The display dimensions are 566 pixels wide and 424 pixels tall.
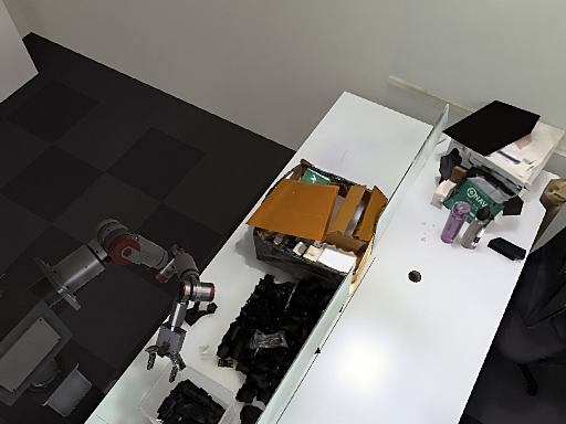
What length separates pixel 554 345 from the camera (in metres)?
2.441

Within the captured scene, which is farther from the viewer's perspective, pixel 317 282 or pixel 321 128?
pixel 321 128

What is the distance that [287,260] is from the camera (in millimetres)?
2262

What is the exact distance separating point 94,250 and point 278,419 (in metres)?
0.932

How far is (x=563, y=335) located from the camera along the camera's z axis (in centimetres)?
244.4

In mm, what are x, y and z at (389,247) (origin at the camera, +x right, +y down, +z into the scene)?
(486, 164, 2422)

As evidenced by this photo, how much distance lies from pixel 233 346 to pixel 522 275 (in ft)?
4.577

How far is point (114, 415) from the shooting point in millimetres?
2015

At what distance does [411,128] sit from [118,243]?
1.767 m

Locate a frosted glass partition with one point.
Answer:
(337, 304)

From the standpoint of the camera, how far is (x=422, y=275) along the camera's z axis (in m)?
2.339

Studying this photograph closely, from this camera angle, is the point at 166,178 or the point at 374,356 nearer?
the point at 374,356

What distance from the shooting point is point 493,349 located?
2805 millimetres

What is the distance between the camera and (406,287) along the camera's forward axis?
90.81 inches

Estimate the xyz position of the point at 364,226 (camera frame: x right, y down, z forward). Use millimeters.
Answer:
(336, 62, 2202)

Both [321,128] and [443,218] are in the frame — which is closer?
[443,218]

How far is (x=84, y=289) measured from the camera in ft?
10.336

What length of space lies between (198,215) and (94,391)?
1544 millimetres
